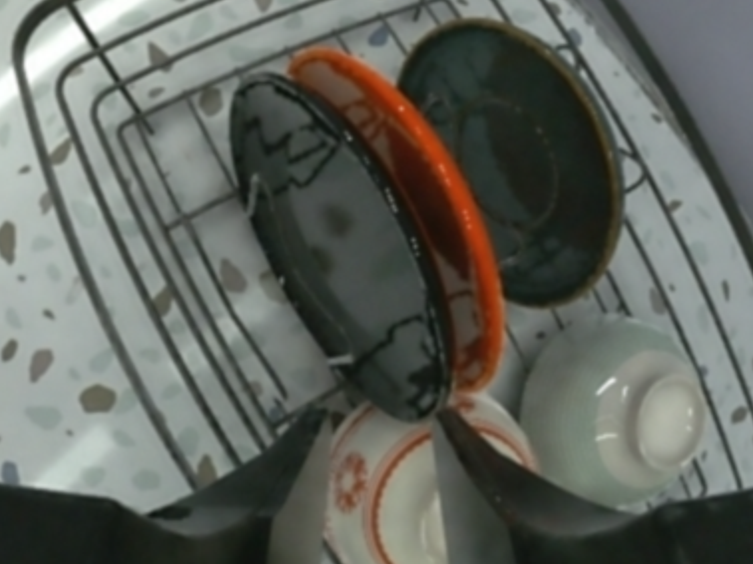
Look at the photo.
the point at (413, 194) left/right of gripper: right
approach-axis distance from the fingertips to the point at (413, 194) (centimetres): 8.9
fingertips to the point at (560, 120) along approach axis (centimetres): 11.5
